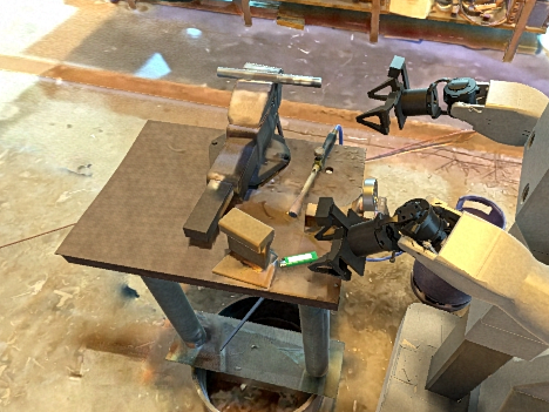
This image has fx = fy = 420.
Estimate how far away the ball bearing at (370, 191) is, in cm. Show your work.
Physical span ≈ 6.3 cm
Opposite edges: (370, 178), (370, 211)
Span in the image = 211 - 178 = 33 px
Distance from the camera = focal length × physical span / span in the image = 420 × 6.3 / 33 = 80.2 cm
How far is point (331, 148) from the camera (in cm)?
111.1
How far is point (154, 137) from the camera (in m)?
1.145
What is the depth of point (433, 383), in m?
1.370
